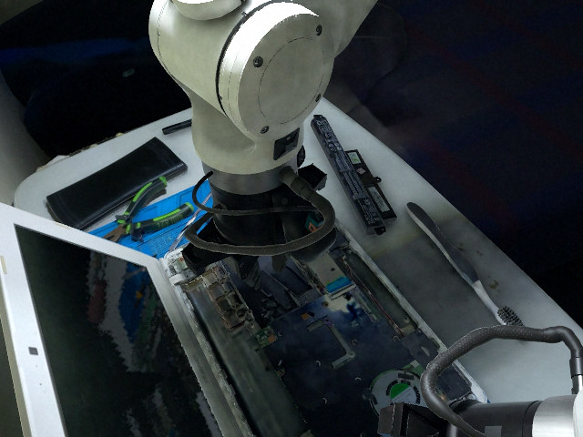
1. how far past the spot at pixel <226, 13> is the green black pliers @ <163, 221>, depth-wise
The depth of the green black pliers @ <163, 221> exceeds that of the spot at pixel <226, 13> by 31.8 cm.
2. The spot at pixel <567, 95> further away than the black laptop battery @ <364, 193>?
Yes
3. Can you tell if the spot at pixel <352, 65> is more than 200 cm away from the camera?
No
